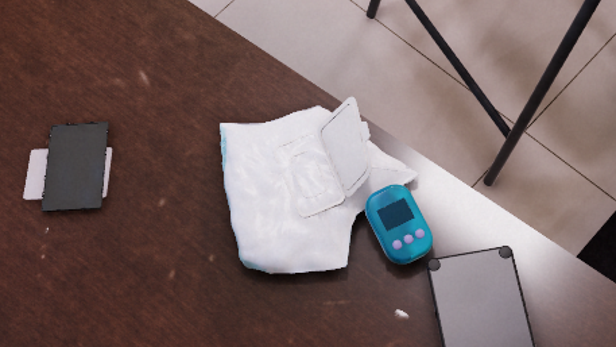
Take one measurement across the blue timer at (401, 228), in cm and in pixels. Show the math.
Physical span: about 7.4 cm
Opposite edges: (380, 189), (417, 258)
Span in pixels = sqrt((417 - 380)^2 + (258 - 189)^2) = 78 px
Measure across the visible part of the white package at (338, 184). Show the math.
Physical span: about 18.3 cm
Opposite edges: (229, 206), (413, 169)
Span in pixels = sqrt((413 - 229)^2 + (206 - 169)^2) = 188 px
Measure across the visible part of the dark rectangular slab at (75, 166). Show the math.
Physical span: about 6.3 cm
Opposite edges: (46, 164), (104, 169)
Span in pixels = sqrt((104 - 46)^2 + (169 - 164)^2) = 58 px
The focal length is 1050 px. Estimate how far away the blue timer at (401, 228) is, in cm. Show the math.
Depth = focal length * physical span / span in pixels = 1050 * 7.4 / 78 = 99.6 cm
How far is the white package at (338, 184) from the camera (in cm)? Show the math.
Depth = focal length * physical span / span in pixels = 1050 * 18.3 / 188 = 102.2 cm
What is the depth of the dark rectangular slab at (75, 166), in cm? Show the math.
Depth = focal length * physical span / span in pixels = 1050 * 6.3 / 58 = 114.1 cm
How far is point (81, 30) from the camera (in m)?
1.16
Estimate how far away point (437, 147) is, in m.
1.86
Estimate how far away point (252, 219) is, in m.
1.00
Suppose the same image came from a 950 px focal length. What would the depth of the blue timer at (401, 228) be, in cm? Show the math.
Depth = focal length * physical span / span in pixels = 950 * 7.4 / 78 = 90.1 cm
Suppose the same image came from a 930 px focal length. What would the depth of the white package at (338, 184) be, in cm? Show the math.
Depth = focal length * physical span / span in pixels = 930 * 18.3 / 188 = 90.5 cm
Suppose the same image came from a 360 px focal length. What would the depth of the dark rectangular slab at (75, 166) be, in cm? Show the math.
Depth = focal length * physical span / span in pixels = 360 * 6.3 / 58 = 39.1 cm
